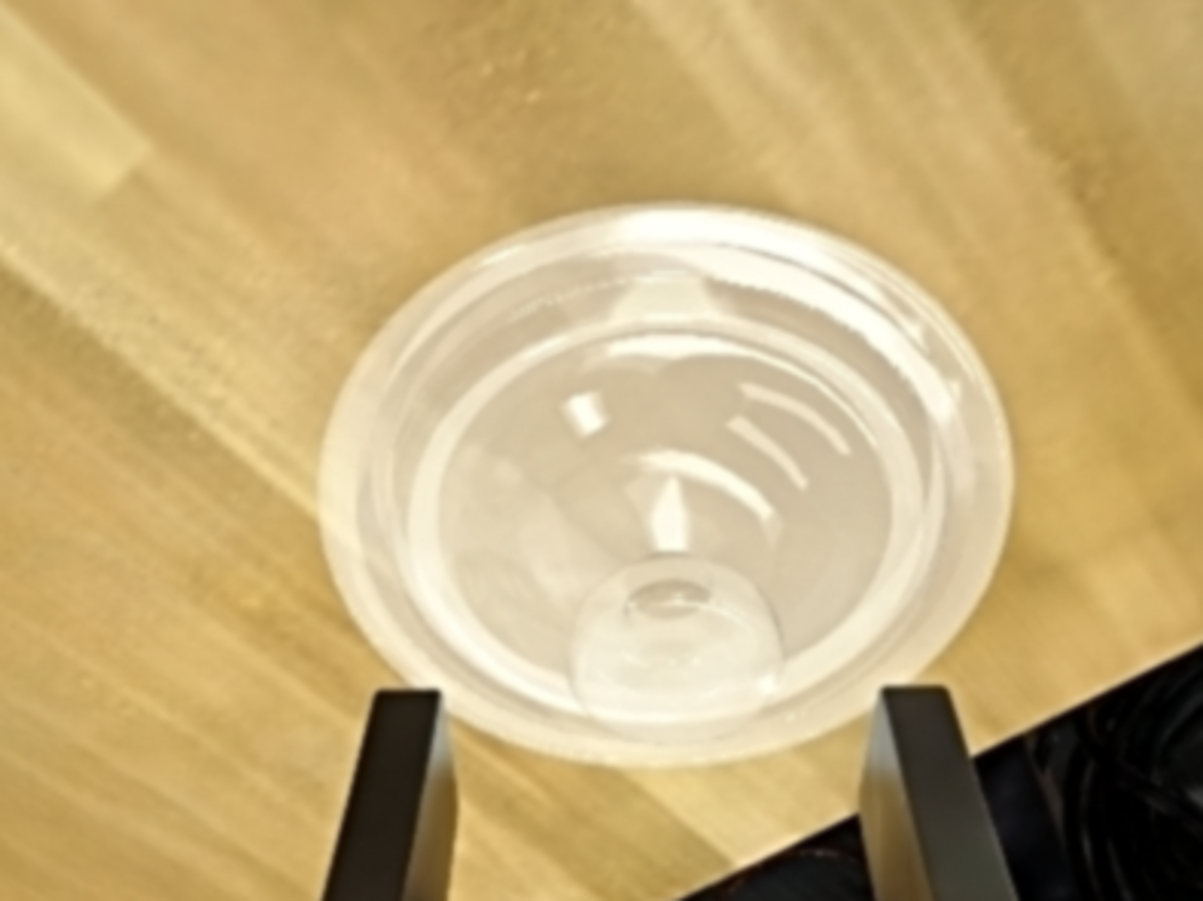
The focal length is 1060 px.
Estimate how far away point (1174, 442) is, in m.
0.150
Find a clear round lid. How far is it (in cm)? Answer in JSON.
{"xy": [762, 455], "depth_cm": 12.9}
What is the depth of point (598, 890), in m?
0.205
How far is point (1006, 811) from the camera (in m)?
0.442
